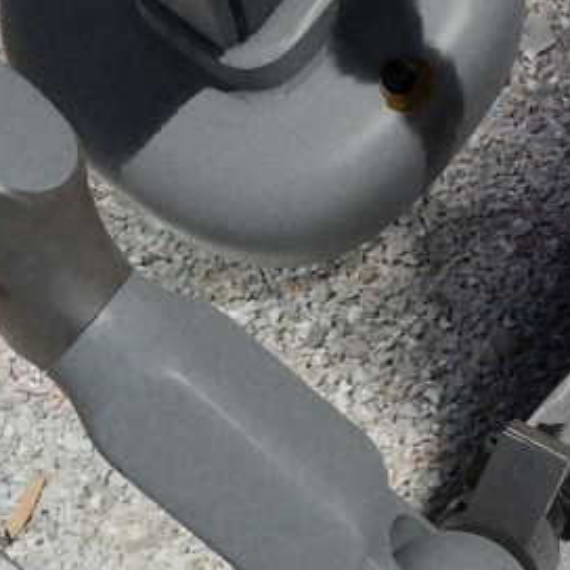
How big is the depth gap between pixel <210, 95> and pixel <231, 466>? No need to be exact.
It's 4 feet farther away.
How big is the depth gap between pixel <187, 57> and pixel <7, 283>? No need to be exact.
It's 4 feet farther away.
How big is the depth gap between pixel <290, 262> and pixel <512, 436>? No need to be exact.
It's 4 feet farther away.
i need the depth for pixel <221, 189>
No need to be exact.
I'd say 7 feet.
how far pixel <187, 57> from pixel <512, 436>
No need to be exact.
Best guess: 4 feet.
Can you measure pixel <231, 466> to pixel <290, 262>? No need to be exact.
I'd say 4 feet.
